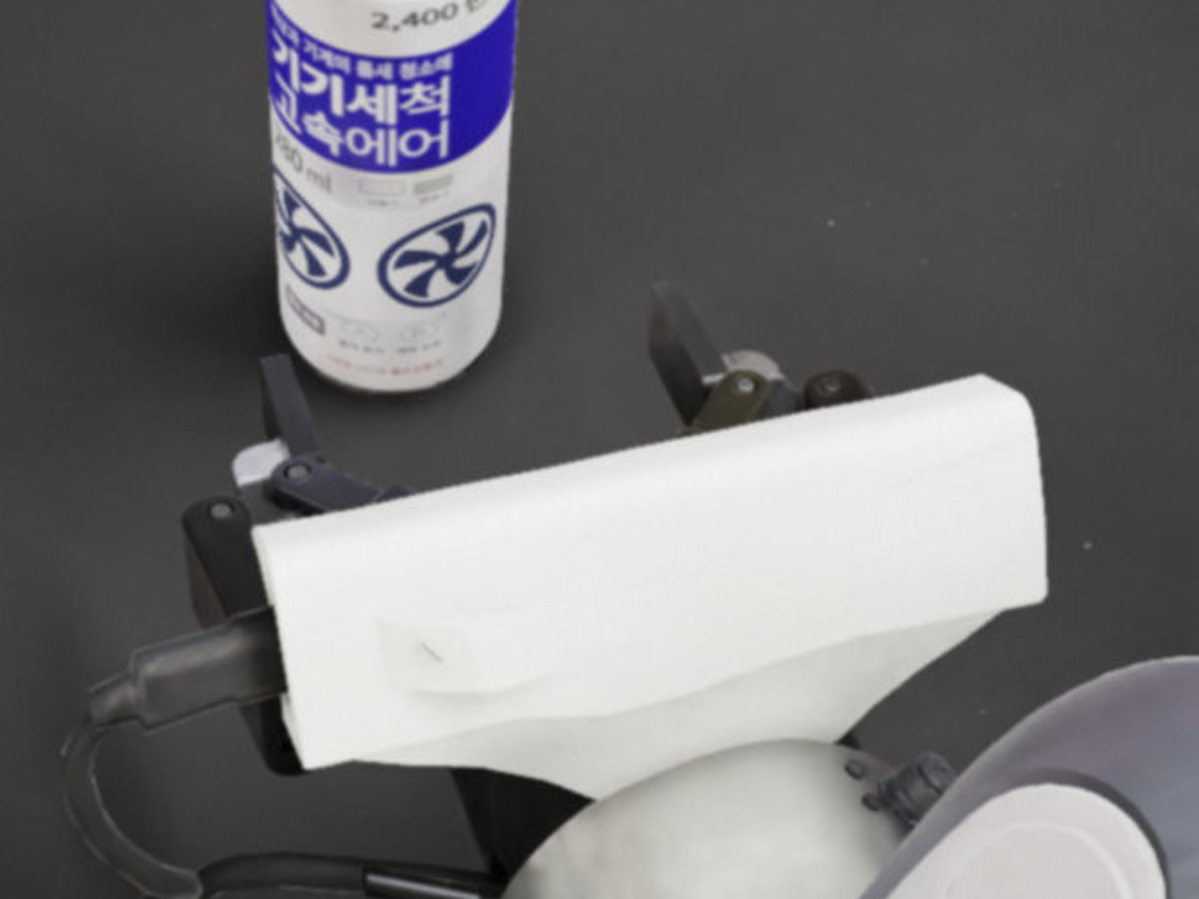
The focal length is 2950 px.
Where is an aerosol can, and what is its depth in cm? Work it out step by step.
Pixel: (396, 114)
Edge pixels: (272, 146), (508, 158)
Apparent size = √((508 - 272)² + (158 - 146)²) = 236 px
Actual size ≈ 5.9 cm
Depth = focal length × actual size / apparent size = 2950 × 5.9 / 236 = 73.8 cm
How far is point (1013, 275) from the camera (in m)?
0.821
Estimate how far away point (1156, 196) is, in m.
0.838
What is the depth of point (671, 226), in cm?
82.9
